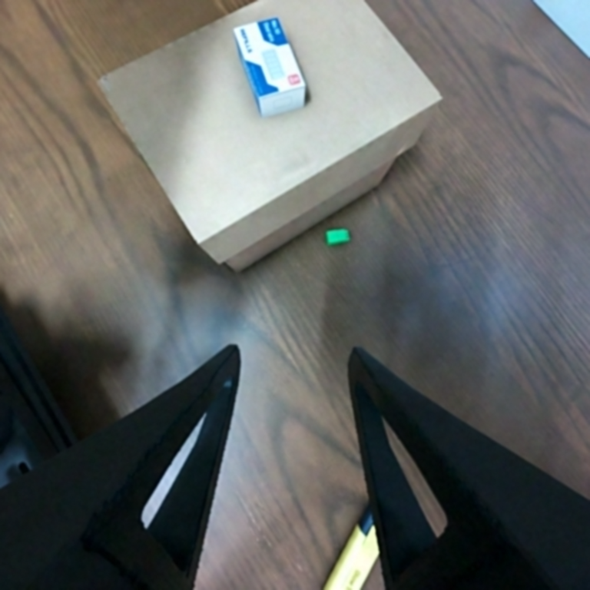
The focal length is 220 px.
Identify the one closer to the camera: the yellow highlighter at (349, 576) or the brown cardboard box at (202, 78).
A) the brown cardboard box
B) the yellow highlighter
A
What distance separates the spot at (500, 28) from the camera?
A) 11 in
B) 6 in
A
Can you tell how far the spot at (311, 582) is from the camera?
A) 5 in
B) 8 in
B
